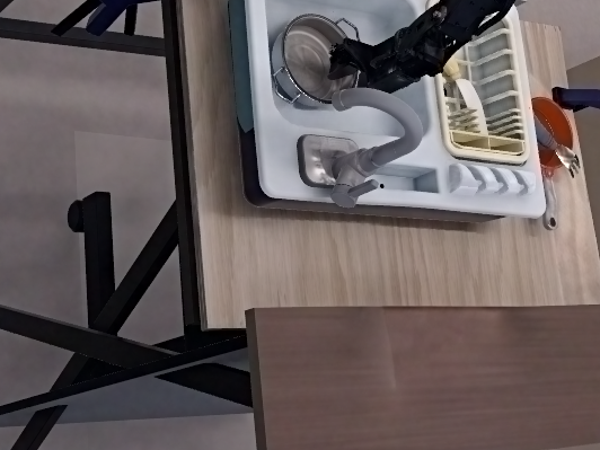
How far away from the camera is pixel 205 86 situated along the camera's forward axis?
4.190ft

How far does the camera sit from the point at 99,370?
1.865 metres

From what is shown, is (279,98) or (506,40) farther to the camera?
(506,40)

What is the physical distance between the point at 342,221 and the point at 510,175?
194 millimetres

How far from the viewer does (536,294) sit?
4.896ft

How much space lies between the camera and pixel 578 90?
62.66 inches

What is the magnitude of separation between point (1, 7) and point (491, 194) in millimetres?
711

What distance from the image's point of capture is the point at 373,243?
136.2 cm

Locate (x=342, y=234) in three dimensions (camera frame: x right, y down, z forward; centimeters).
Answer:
(4.6, 1.0, 133.8)

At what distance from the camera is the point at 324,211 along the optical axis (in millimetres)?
1311

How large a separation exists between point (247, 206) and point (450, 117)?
0.296 metres

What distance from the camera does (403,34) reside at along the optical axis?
48.19 inches

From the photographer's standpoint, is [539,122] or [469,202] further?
[539,122]

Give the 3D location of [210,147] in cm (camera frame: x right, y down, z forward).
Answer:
(-9.2, -8.0, 126.3)

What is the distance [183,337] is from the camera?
167.4cm

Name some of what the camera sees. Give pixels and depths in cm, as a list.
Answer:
- yellow dish rack (459, 148): 134.7 cm

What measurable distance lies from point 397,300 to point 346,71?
10.27 inches

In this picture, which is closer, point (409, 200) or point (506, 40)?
point (409, 200)
